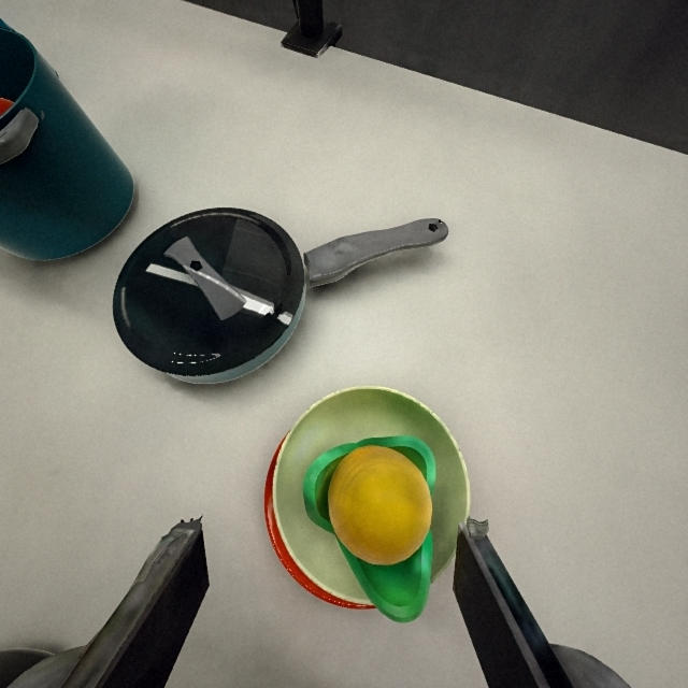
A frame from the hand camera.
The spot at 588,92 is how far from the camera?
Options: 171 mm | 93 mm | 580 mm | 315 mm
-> 580 mm
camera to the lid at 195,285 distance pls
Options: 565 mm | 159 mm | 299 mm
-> 159 mm
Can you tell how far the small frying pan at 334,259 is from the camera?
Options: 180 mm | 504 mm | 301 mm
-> 180 mm
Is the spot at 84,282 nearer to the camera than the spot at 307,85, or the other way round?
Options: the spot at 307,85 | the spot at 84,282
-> the spot at 84,282
